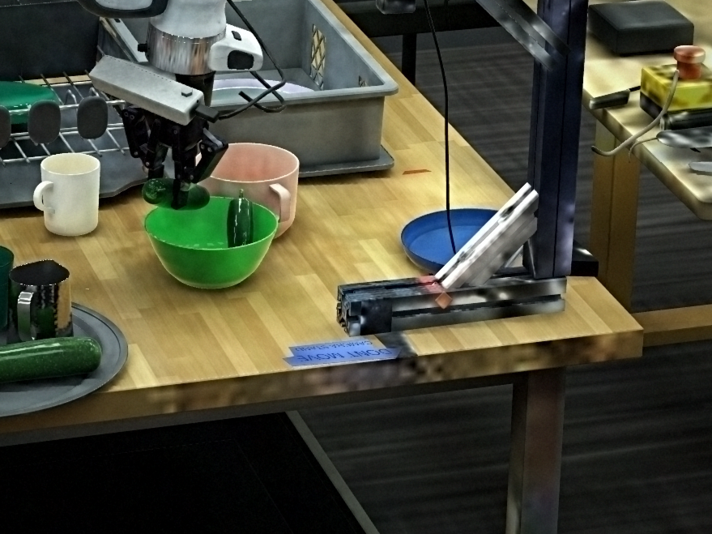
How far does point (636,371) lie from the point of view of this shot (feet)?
16.3 feet.

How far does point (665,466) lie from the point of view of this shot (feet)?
15.3 feet.

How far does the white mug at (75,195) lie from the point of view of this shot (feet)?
11.8 feet.

